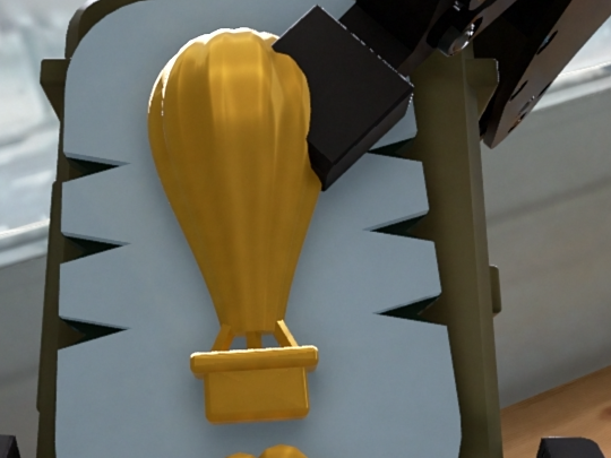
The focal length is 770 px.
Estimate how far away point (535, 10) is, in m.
0.132
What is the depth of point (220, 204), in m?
0.098
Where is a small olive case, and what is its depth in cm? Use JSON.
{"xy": [209, 288], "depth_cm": 10.1}
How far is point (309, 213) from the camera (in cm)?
10.3
